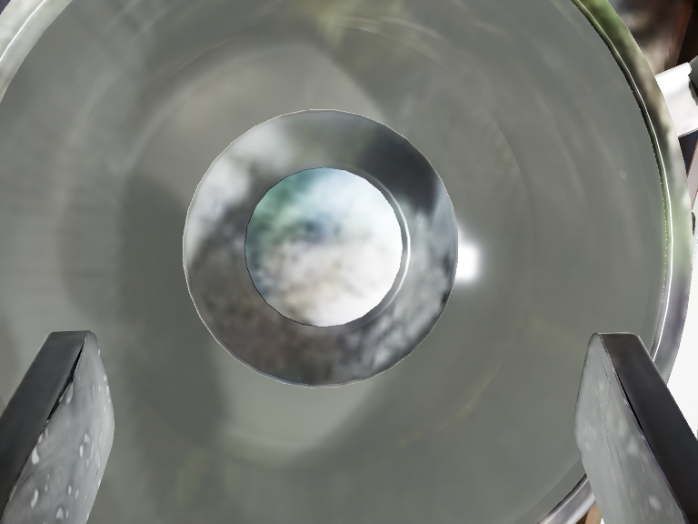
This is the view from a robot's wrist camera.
Prompt: Checking: how far is the surface at (353, 357) from my camera right now, in centimetres?
Response: 14.2 cm.

Prompt: Along the viewing direction, how far away is the surface at (676, 58), in centimetres?
Response: 34.7 cm from the camera.

Prompt: what depth is the surface at (614, 457) at
(Unit: centimetres)
Response: The depth is 10.2 cm.

Prompt: How big is the depth gap between the surface at (614, 37) and the surface at (356, 337), in centimetres?
Response: Estimated 4.9 cm.

Prompt: distance camera the surface at (325, 382)
(Unit: centimetres)
Response: It's 14.3 cm away.

Prompt: what's the real distance the surface at (614, 37) to the surface at (356, 337)
(Unit: centimetres)
Response: ~10.9 cm

Prompt: is the surface at (265, 162) closer than 20 cm to the camera
(yes/no)
Response: Yes.

